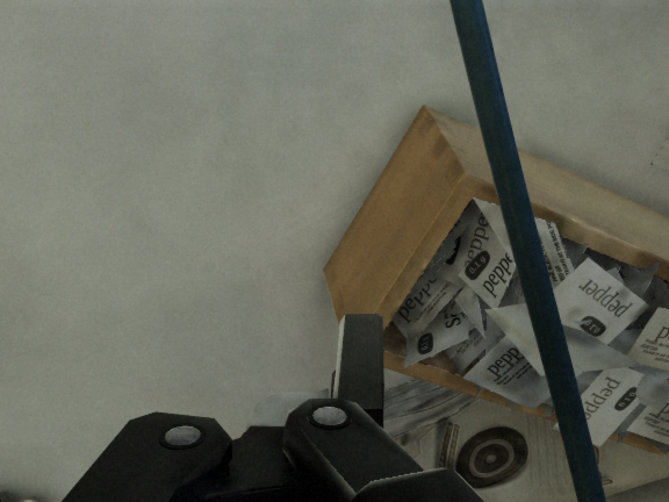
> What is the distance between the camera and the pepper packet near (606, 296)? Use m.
0.356 meters.
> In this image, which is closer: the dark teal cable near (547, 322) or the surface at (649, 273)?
The dark teal cable near (547, 322).
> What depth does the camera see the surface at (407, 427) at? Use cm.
47.8 centimeters.
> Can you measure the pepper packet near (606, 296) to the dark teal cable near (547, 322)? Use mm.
104 millimeters.
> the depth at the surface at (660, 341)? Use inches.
14.7 inches.
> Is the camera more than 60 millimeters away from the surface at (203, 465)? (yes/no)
Yes.
